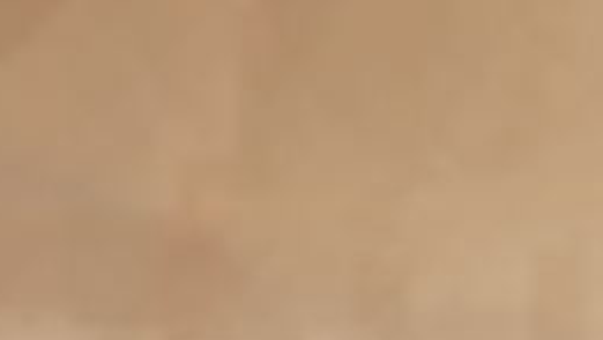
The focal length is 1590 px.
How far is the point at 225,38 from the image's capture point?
18.2cm

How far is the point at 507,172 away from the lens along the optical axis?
7.41 inches

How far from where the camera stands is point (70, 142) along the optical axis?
191mm

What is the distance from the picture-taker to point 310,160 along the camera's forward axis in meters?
0.190

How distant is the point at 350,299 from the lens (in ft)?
0.658

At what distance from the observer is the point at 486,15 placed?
0.177 meters

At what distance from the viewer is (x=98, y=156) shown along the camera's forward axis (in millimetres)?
192

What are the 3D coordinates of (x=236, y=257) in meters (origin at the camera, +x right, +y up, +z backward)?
(-0.008, -0.011, -0.198)

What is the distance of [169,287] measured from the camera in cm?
20.2

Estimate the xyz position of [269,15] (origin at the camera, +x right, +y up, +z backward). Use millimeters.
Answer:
(-4, 18, -179)

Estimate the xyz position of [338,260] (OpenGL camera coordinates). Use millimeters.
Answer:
(5, -11, -197)

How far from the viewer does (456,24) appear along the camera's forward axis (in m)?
0.178

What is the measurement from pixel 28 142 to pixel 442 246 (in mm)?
52
